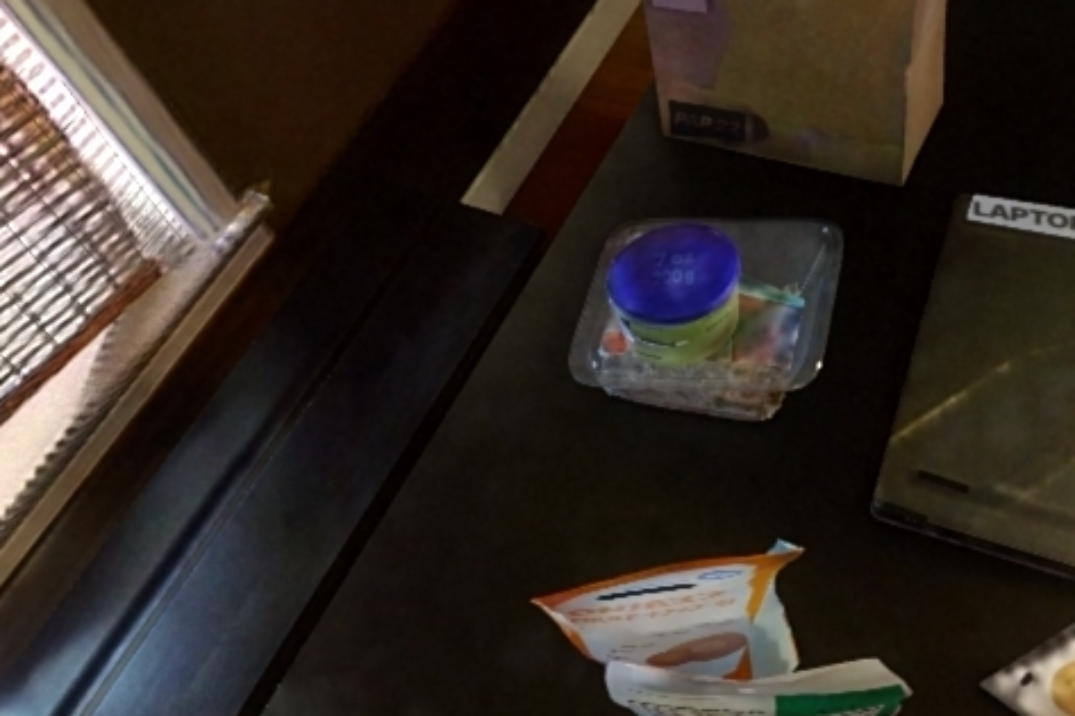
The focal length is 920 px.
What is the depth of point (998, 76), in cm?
83.8
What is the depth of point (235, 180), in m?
1.217
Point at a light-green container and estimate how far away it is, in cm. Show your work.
Location: (721, 328)
Edge pixels: (629, 346), (738, 319)
Span in pixels = √((738 − 629)² + (346 − 319)²) = 112 px
Actual span ≈ 8.0 cm
Distance from the camera = focal length × actual span / span in pixels = 920 × 8.0 / 112 = 65.7 cm
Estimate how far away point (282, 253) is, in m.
1.343
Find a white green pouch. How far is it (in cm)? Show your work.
Location: (794, 708)
Edge pixels: (630, 709), (899, 709)
Span in pixels = 899 − 630 = 269 px
Actual span ≈ 13.6 cm
Distance from the camera = focal length × actual span / span in pixels = 920 × 13.6 / 269 = 46.5 cm
